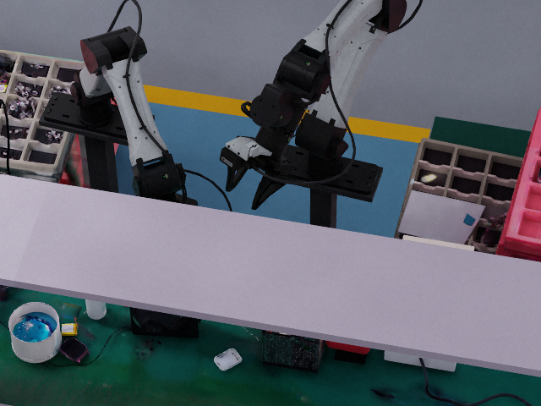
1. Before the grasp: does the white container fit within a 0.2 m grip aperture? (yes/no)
yes
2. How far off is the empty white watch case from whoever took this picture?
3.60 m
